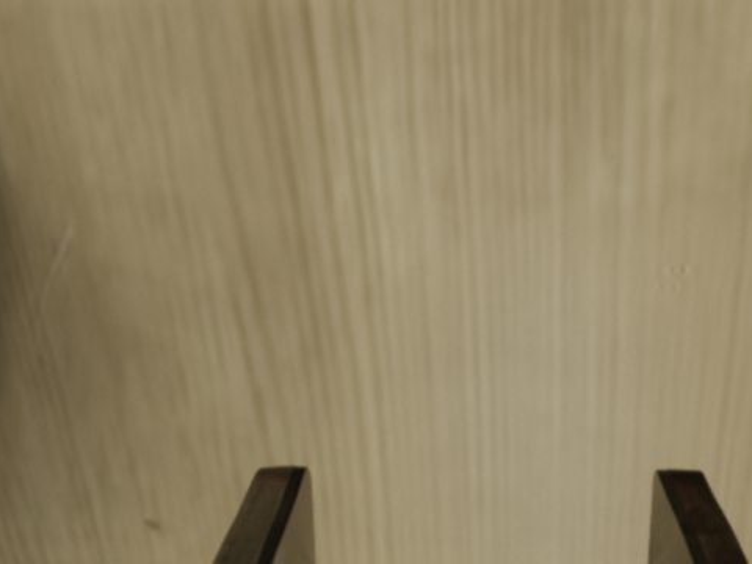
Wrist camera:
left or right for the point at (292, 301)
left

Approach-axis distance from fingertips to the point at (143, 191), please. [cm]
approximately 8.2 centimeters

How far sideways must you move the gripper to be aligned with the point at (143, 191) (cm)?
7.4 centimeters left

